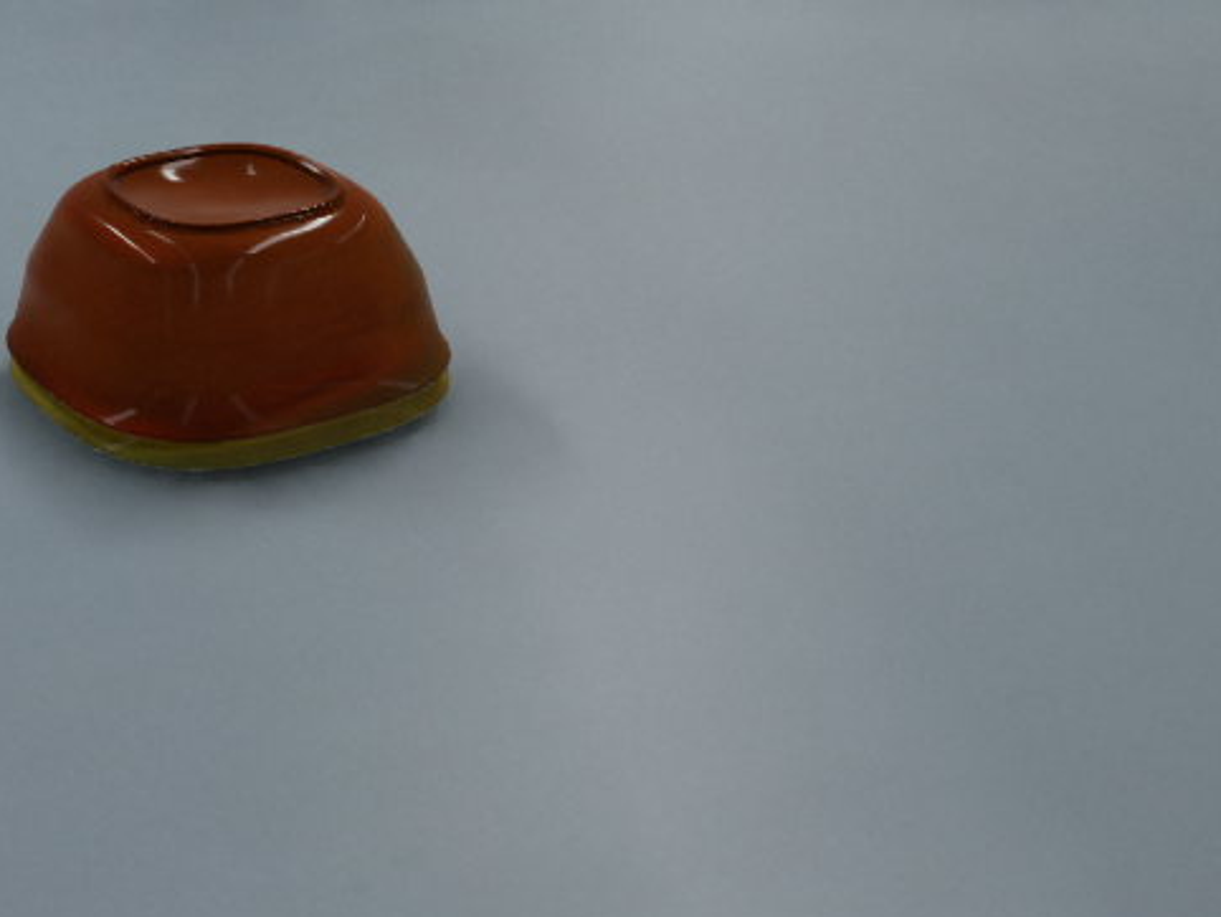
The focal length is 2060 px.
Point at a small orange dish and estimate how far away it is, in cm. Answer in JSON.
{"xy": [226, 279], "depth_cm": 44.4}
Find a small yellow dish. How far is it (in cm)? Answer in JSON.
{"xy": [138, 447], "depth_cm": 45.5}
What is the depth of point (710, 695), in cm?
38.6
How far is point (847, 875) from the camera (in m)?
0.342
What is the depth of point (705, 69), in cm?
71.7
